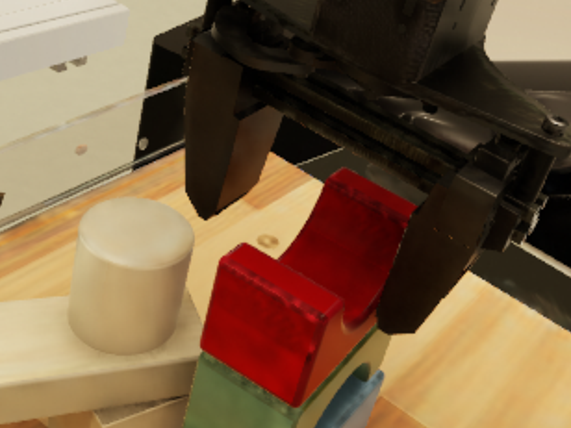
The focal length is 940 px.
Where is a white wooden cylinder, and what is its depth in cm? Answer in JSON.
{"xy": [149, 288], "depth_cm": 22.7}
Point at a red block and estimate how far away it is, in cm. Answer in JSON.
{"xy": [351, 254], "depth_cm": 25.0}
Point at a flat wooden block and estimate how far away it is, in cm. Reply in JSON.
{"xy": [56, 375], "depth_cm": 22.8}
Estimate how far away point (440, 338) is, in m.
0.346
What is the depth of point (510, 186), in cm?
21.5
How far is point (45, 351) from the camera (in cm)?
23.3
